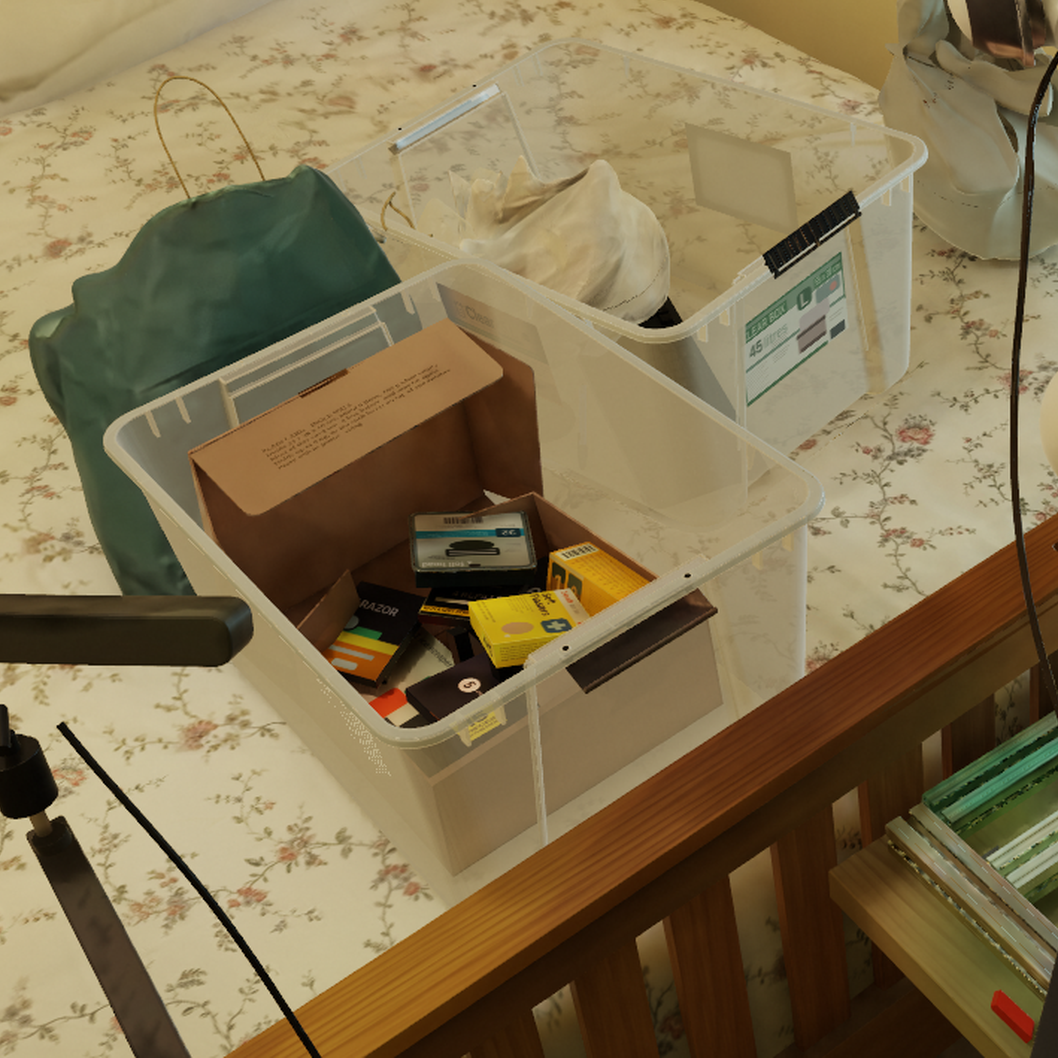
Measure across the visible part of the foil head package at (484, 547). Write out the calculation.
Physical size ≈ 10.8 cm
Endpoints: (410, 550), (533, 546)
Size in pixels = √((533 − 410)² + (550 − 546)²) = 123 px
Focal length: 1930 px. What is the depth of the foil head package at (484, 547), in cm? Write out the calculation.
Depth = focal length × physical size ÷ size in pixels = 1930 × 10.8 ÷ 123 = 169.5 cm
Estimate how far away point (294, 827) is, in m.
1.614
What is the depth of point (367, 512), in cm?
178.4
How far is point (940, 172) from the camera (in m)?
1.974
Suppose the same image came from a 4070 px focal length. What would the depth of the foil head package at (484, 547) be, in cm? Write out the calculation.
Depth = focal length × physical size ÷ size in pixels = 4070 × 10.8 ÷ 123 = 357.4 cm
